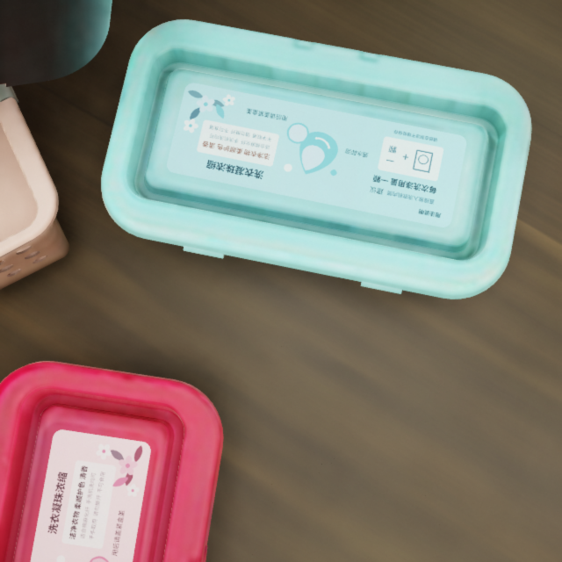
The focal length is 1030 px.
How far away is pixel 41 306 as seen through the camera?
1.814 ft

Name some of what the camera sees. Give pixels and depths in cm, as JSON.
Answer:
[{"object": "turquoise plastic lidded box", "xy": [362, 183], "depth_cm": 45.8}]

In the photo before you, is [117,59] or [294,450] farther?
[117,59]

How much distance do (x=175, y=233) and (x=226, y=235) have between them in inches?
0.90

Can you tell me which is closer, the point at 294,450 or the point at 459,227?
the point at 459,227

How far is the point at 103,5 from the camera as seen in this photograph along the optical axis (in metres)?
0.34

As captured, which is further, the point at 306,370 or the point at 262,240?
the point at 306,370

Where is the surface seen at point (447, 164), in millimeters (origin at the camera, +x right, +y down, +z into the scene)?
(74, -52, 458)

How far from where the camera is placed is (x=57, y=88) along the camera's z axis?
1.880ft

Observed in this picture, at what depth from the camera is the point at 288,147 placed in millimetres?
462

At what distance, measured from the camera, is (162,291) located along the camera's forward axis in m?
0.55

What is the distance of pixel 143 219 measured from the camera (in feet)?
1.49

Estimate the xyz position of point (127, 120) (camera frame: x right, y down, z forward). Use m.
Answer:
(-0.069, -0.072, 0.462)

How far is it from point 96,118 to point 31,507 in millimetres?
226

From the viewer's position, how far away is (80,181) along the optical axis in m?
0.56

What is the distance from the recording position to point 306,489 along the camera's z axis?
532 millimetres

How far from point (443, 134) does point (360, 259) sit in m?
0.07

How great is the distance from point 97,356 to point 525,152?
245 millimetres
